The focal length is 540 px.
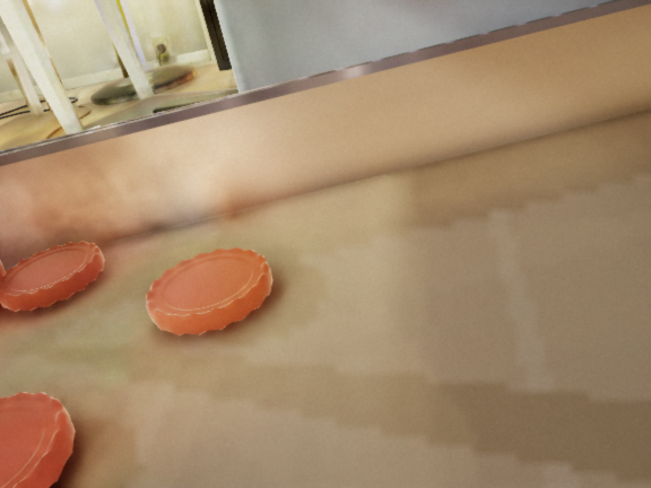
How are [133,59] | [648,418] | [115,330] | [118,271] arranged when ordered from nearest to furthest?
[648,418]
[115,330]
[118,271]
[133,59]

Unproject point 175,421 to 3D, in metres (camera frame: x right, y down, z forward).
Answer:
(-0.029, 0.034, 0.102)

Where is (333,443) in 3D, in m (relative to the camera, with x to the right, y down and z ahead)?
(0.001, 0.034, 0.091)

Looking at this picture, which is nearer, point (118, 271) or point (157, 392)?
point (157, 392)

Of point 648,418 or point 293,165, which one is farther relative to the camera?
point 293,165

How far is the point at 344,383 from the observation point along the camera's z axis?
103 mm

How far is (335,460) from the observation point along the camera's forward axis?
0.290 ft

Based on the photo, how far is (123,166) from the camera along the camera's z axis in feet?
0.572

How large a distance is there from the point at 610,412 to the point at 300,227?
99 millimetres

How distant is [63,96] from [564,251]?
1319mm

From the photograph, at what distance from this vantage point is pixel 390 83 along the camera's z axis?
0.176 meters

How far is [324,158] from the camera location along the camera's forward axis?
0.184 metres

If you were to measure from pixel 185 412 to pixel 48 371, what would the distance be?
0.144 ft

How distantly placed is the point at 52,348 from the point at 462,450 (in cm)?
10.2

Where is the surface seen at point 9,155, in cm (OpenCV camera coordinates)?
(-10.1, -2.8, 16.6)

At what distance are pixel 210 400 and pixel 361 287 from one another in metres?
0.045

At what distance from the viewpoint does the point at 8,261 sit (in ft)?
0.600

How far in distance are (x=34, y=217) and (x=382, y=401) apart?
0.460 ft

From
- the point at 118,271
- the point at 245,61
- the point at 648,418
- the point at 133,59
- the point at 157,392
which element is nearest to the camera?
the point at 648,418

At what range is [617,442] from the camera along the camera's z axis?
8.3 centimetres

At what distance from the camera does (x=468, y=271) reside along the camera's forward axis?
0.421 ft

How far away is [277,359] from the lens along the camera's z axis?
0.113 m

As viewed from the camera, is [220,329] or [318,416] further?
[220,329]
